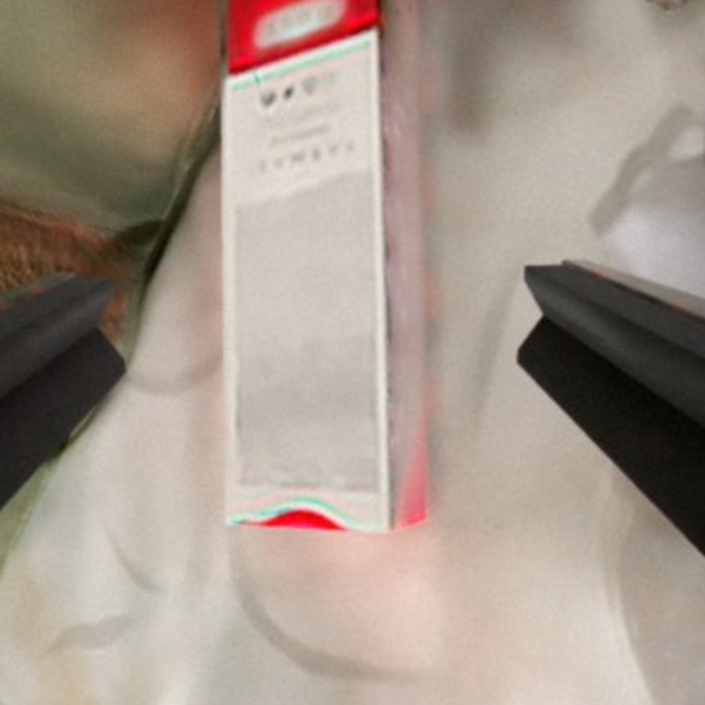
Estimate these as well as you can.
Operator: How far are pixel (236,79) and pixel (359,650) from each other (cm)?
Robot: approximately 21 centimetres
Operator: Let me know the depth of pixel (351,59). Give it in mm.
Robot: approximately 183 millimetres
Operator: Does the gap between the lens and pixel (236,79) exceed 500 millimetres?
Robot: no
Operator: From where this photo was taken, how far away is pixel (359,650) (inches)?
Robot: approximately 9 inches
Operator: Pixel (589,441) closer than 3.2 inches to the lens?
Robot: no
